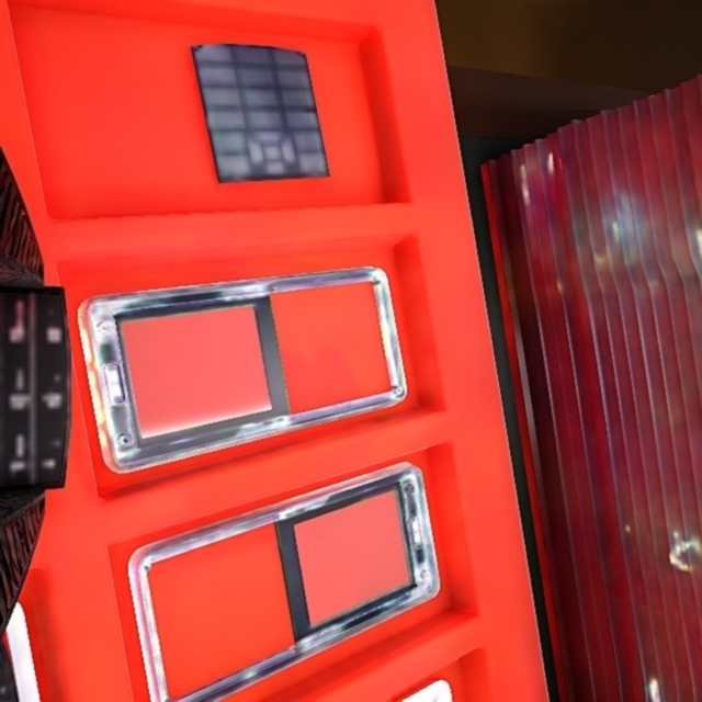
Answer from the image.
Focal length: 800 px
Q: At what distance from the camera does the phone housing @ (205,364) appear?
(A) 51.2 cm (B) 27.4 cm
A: (B) 27.4 cm
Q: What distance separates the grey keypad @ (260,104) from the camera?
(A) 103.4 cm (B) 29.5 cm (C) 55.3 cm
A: (B) 29.5 cm
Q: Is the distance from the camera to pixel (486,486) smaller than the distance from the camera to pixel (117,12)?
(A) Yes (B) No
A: (B) No
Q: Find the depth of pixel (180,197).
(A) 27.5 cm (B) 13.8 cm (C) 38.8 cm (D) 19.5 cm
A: (A) 27.5 cm
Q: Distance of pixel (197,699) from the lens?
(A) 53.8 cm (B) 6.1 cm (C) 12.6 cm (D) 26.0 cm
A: (D) 26.0 cm
